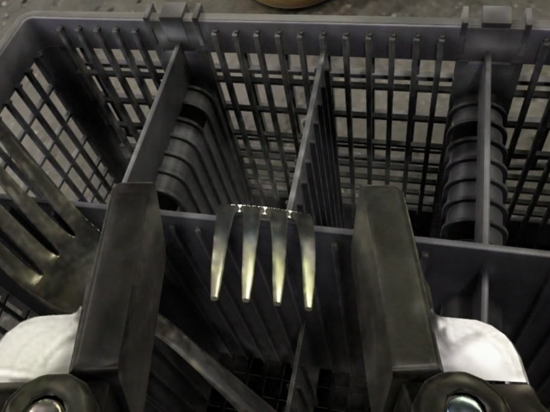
Figure out the distance from the fingertips to point (503, 25). Give it in cm. Roughly is fine. Use a full sentence.
The separation between the fingertips and point (503, 25) measures 10 centimetres.

how far sideways is point (31, 186) from the tool tip
Give it in cm. Roughly is fine. Use a full sentence.
Laterally, point (31, 186) lies away from the gripper tips by 8 centimetres left.

aim check on point (446, 41), tolerance 2.4 centimetres
nope

What's the approach distance from the fingertips to point (31, 186)? Give it in cm. Roughly is fine. Use a full sentence.
The axial distance from the jaws to point (31, 186) is 8 centimetres.

Ignoring left-right and up-down, how far ahead of the fingers along the tool axis is point (446, 41)? Give it in cm. Roughly is fine. Use a full sentence.
Measured along the approach axis, the fingertips are short of point (446, 41) by 8 centimetres.

